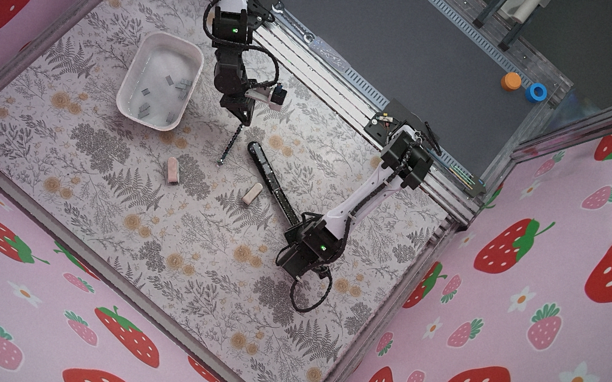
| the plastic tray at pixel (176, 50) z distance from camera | 49.4 in |
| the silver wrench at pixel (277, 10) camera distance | 51.5 in |
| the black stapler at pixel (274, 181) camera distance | 48.4 in |
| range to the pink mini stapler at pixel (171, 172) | 46.4 in |
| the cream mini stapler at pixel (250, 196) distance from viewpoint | 47.4 in |
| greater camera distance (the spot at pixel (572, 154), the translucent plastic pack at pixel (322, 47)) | The translucent plastic pack at pixel (322, 47) |
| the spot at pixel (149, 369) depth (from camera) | 34.6 in |
